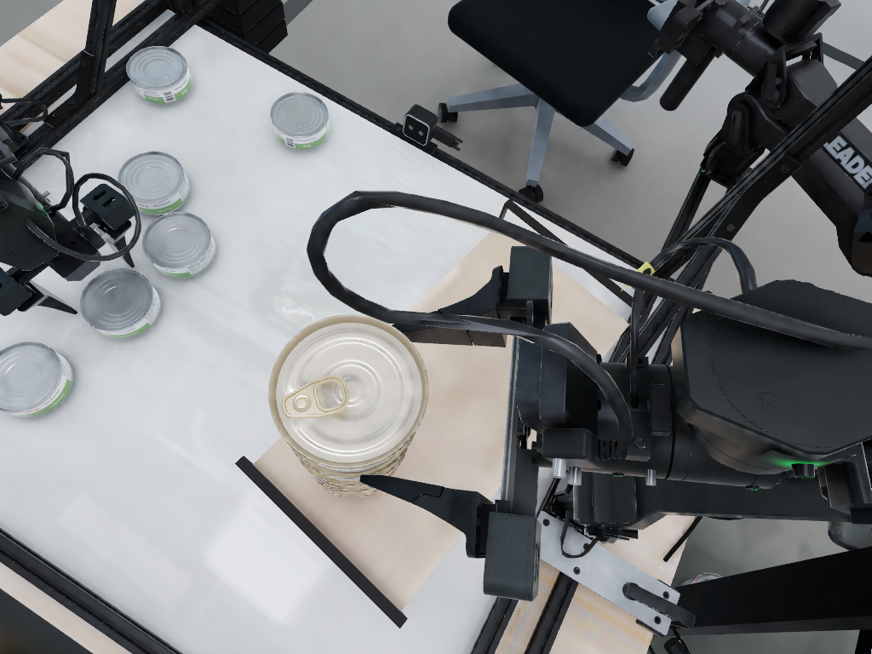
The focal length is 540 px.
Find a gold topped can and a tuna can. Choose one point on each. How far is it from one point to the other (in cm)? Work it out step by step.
Gold topped can: pixel (356, 378), depth ≈ 30.2 cm
Tuna can: pixel (170, 253), depth ≈ 71.1 cm
Offset across the image ≈ 32.9 cm
Depth offset = 71.1 - 30.2 = 40.9 cm
Straight-line distance = √(offset across the image² + depth offset²) = √(32.9² + 40.9²) = 52.5 cm
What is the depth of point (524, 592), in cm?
23.6
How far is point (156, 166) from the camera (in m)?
0.76
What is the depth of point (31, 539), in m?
0.60
